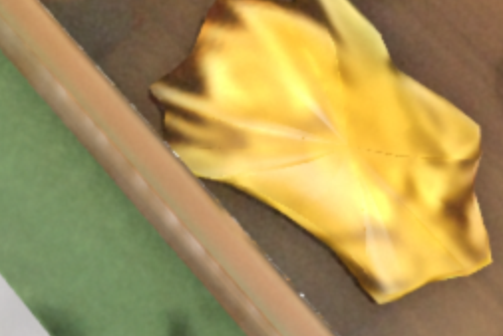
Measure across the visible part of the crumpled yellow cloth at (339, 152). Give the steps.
True size: about 14.9 cm
Opposite edges: (205, 19), (464, 276)
Size in the image = sqrt((464 - 205)^2 + (276 - 19)^2) = 365 px
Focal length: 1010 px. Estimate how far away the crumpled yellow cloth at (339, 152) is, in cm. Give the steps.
Depth = focal length * true size / size in the image = 1010 * 14.9 / 365 = 41.2 cm
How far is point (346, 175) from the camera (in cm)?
40.9
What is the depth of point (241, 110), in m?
0.417
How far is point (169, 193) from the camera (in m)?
0.391
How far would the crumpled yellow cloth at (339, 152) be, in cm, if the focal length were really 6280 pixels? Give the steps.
Depth = focal length * true size / size in the image = 6280 * 14.9 / 365 = 256.4 cm
